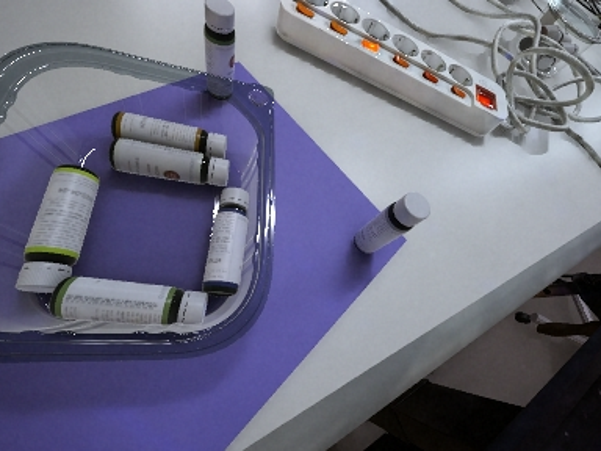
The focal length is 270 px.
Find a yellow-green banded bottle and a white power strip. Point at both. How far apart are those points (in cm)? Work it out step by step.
Yellow-green banded bottle: at (77, 196), depth ≈ 17.0 cm
White power strip: at (484, 110), depth ≈ 33.8 cm
Difference in the image plane ≈ 38.3 cm
Depth difference = 33.8 − 17.0 = 16.8 cm
Straight-line distance = √(difference in the image plane² + depth difference²) = √(38.3² + 16.8²) = 41.8 cm
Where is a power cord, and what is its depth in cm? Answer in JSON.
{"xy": [531, 77], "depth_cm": 43.4}
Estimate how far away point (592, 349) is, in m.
0.277
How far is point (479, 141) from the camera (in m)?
0.376
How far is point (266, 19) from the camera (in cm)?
33.5
